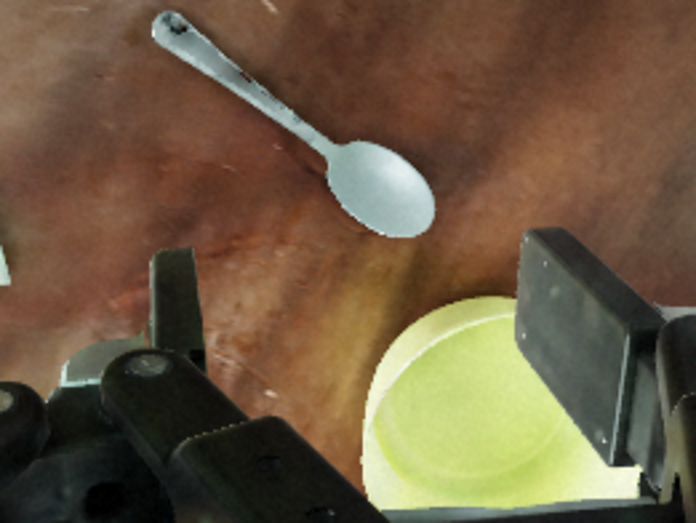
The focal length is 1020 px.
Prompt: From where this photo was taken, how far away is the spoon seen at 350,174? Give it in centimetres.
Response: 42.3 cm.

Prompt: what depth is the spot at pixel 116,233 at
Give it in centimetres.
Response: 41.4 cm.

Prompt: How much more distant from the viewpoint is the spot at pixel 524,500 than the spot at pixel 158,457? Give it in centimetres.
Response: 37.0 cm.

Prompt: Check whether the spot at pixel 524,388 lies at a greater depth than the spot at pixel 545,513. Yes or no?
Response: Yes.

